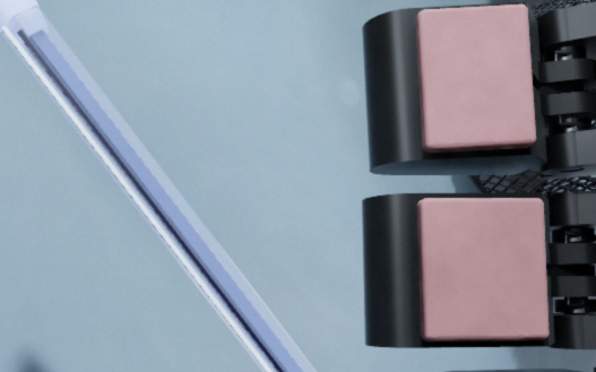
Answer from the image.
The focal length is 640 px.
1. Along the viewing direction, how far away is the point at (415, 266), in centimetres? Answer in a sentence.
The point at (415, 266) is at a depth of 10.7 cm.
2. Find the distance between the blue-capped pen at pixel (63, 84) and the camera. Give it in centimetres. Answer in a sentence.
From the viewpoint of this photo, the blue-capped pen at pixel (63, 84) is 9.4 cm away.
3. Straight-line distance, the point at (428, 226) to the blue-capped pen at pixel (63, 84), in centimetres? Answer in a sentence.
From the point at (428, 226) to the blue-capped pen at pixel (63, 84) it is 6.1 cm.
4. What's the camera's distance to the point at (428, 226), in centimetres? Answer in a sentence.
From where the picture was taken, the point at (428, 226) is about 10.6 cm away.
